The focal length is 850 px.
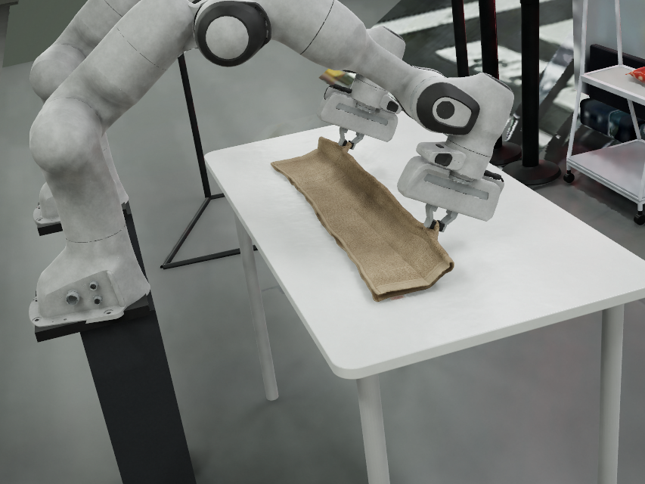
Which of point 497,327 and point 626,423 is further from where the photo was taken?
point 626,423

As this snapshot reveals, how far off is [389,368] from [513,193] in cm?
67.2

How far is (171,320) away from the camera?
3.178 metres

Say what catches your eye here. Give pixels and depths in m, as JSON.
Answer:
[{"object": "brown fabric", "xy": [393, 244], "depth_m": 1.656}]

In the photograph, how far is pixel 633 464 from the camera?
2.148 meters

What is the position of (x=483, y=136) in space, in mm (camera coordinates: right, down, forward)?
(287, -188, 1505)

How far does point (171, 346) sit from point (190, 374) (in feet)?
0.700

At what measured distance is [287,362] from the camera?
110.47 inches

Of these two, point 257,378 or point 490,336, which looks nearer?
point 490,336

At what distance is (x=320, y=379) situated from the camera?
2.693 m

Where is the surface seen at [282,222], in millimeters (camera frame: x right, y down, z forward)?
(-88, -42, 1858)

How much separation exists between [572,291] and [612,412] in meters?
0.317

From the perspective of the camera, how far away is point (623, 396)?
2388 mm

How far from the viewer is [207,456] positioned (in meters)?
2.443

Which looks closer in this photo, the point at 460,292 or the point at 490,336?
the point at 490,336

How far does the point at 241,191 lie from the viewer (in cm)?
205.3

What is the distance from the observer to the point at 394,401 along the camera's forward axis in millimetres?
2531

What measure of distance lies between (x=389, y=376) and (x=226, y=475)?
1.968 feet
